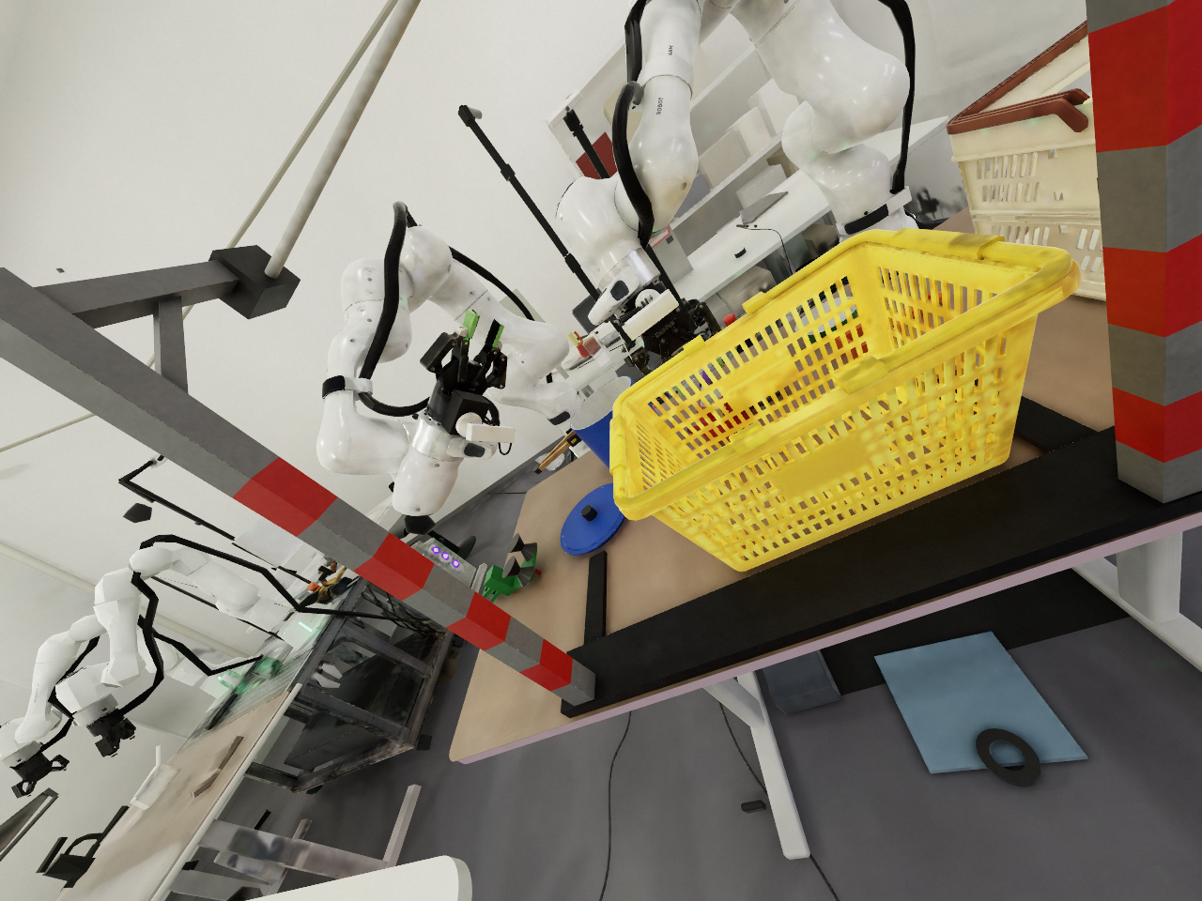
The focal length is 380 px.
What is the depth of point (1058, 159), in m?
0.363
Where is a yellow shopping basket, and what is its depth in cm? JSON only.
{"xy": [1000, 264], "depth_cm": 27.5}
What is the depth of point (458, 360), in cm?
57.5
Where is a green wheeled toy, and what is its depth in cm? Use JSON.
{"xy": [505, 579], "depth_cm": 72.1}
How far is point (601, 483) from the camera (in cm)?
80.5
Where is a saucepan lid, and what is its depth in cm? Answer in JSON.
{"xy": [592, 515], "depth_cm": 69.5}
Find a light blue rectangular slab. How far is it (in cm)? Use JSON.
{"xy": [944, 704], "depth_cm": 87.7}
